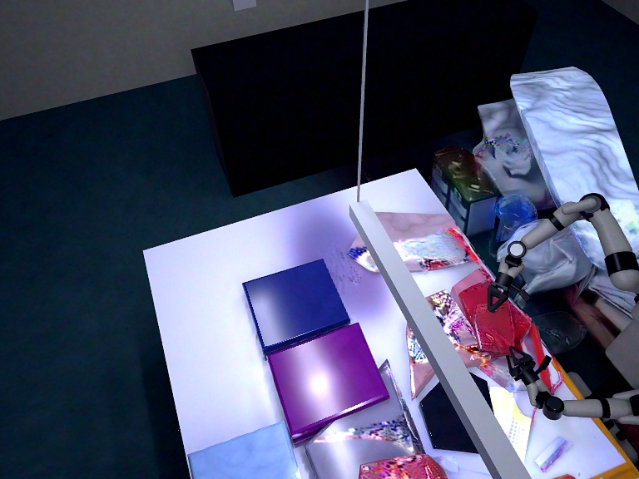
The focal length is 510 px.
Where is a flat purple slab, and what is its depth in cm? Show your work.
Location: (339, 380)
Edge pixels: (278, 397), (373, 358)
Size in pixels = √((373 - 278)² + (397 - 358)²) = 103 px
True size ≈ 36.9 cm
Distance from the camera = focal length × true size / size in pixels = 510 × 36.9 / 103 = 182.7 cm
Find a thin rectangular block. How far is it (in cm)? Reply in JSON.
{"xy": [558, 442], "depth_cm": 179.7}
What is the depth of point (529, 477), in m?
0.738
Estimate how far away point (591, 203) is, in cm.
169.0
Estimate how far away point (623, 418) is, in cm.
169.7
